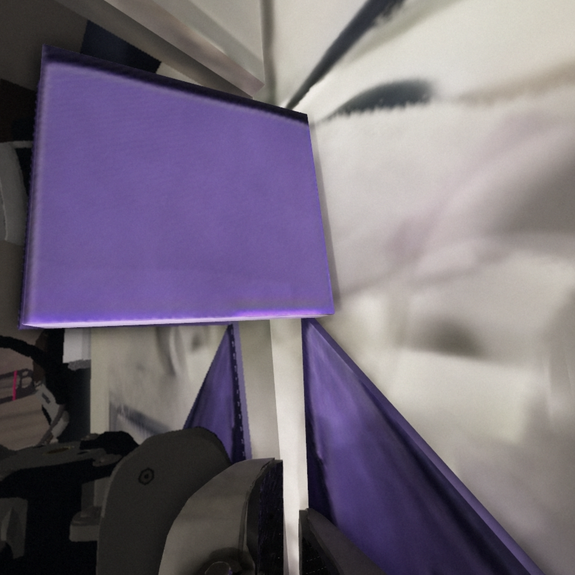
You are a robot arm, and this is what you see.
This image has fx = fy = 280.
depth from camera for the spot at x=336, y=446
[cm] Answer: 8.9 centimetres
If you measured straight from the spot at x=373, y=483 to the spot at x=90, y=167 with a ruler, what would you get in cm? Answer: 11.2 centimetres
What's the length of the vector from the spot at x=437, y=474 to the spot at x=248, y=496 in cm? Answer: 4.6 centimetres
